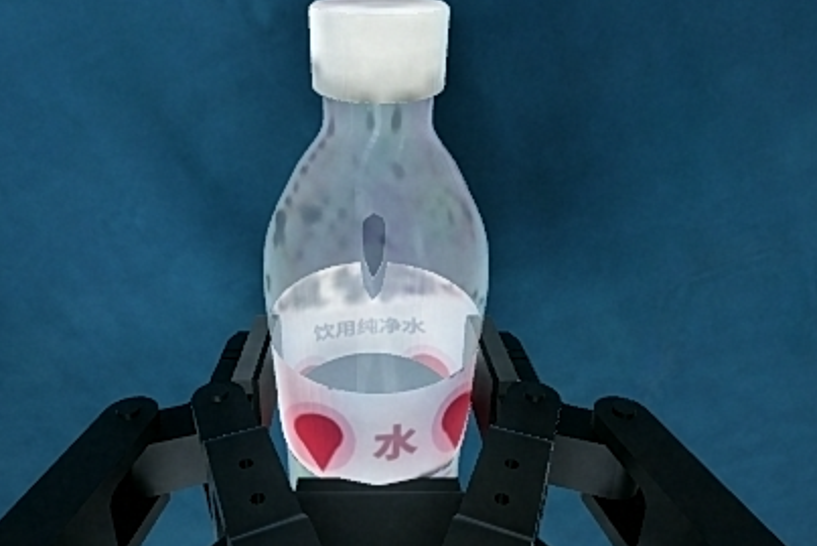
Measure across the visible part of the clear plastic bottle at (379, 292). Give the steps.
True span ≈ 5.5 cm
Endpoints: (266, 292), (486, 292)
Span in pixels = 486 − 266 = 220 px
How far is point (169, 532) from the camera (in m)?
0.270
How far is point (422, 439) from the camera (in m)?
0.154
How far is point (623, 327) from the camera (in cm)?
20.9
